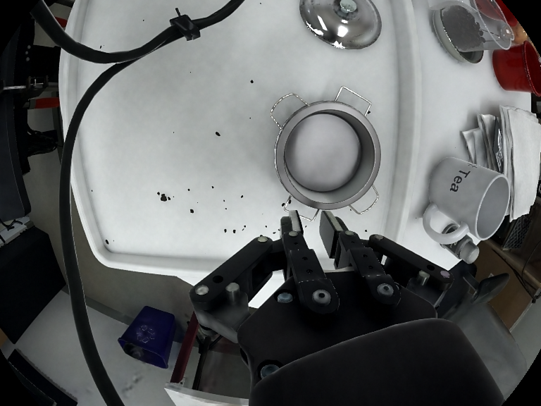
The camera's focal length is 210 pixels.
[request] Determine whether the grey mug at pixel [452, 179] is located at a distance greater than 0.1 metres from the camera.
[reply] yes
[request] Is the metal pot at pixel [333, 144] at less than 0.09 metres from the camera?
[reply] no
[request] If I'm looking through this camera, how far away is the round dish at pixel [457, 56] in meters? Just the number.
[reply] 0.15
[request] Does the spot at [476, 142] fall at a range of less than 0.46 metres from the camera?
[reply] yes
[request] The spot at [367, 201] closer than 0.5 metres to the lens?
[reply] yes
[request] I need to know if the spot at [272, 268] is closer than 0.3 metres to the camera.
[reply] yes
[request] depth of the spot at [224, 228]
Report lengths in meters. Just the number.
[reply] 0.25
